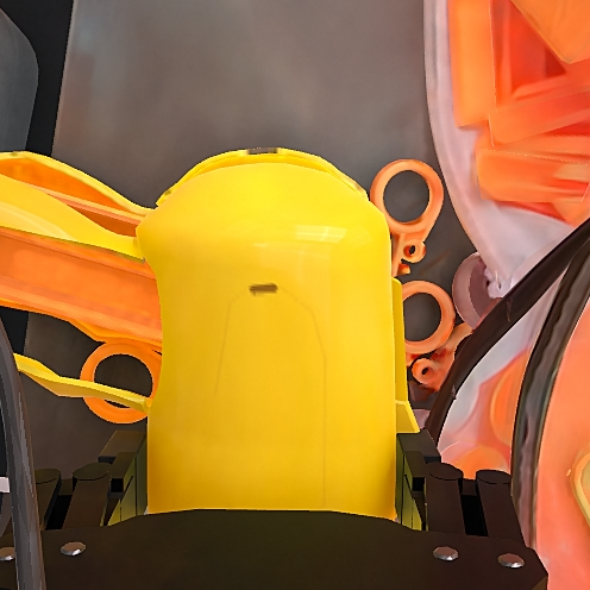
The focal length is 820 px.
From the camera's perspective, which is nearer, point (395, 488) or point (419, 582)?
point (419, 582)

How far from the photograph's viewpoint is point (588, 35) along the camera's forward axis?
218 mm

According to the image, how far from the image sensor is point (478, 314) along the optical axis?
10.71 inches

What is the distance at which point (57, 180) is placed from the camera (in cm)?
23.9

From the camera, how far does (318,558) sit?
0.434 feet

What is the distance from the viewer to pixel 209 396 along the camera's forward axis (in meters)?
0.174

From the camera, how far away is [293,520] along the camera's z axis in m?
0.145

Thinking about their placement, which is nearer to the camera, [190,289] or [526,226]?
[190,289]

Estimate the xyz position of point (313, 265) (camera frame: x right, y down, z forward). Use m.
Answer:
(0.004, -0.006, 0.167)

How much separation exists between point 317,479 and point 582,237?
0.312 ft

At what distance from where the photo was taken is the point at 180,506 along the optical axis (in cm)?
18.3

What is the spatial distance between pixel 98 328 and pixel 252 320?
85mm

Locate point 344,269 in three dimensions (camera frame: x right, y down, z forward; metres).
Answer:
(0.010, -0.005, 0.169)

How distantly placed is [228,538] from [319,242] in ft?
0.200

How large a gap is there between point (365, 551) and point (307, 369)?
0.150ft

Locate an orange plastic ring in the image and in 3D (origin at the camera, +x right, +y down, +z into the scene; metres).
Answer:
[410,228], at (0.037, -0.021, 0.264)

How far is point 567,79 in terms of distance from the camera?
247 mm
